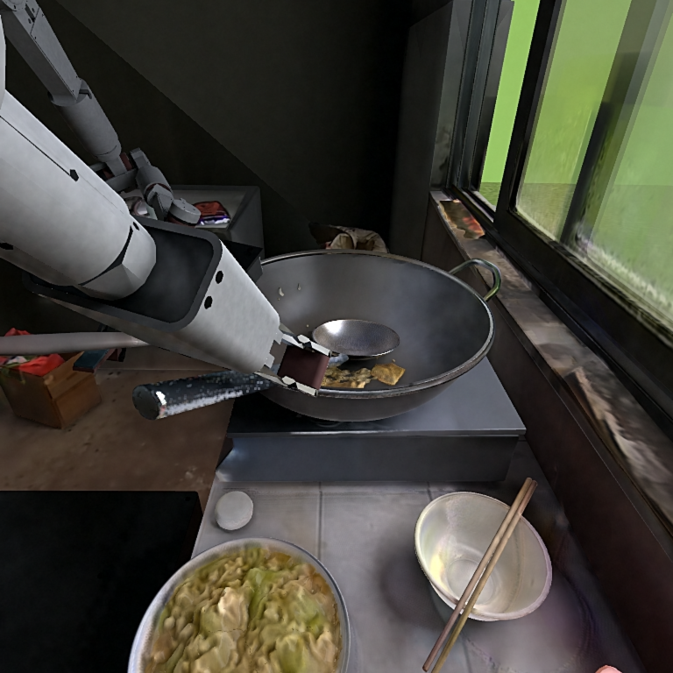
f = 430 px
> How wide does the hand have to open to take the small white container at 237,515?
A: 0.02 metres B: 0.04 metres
B
